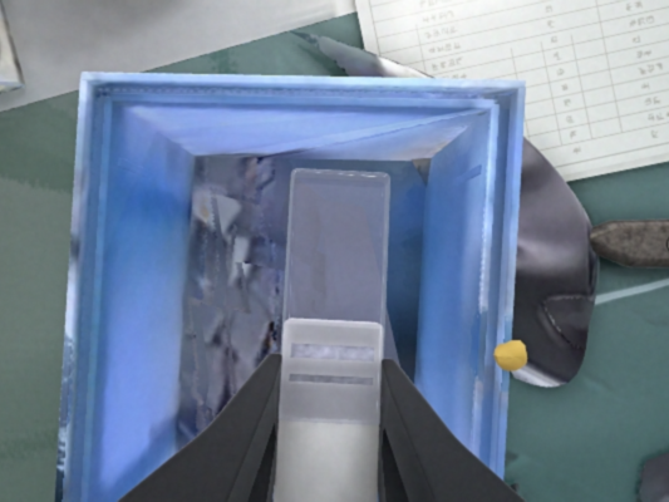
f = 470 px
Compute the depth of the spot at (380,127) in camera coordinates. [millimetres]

142 millimetres

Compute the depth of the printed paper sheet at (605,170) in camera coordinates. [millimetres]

194 millimetres

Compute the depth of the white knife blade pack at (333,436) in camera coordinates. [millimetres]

100 millimetres

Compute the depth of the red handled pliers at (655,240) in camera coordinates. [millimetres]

187 millimetres

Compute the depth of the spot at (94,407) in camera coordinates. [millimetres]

121 millimetres

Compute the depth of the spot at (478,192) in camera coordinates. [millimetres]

128 millimetres

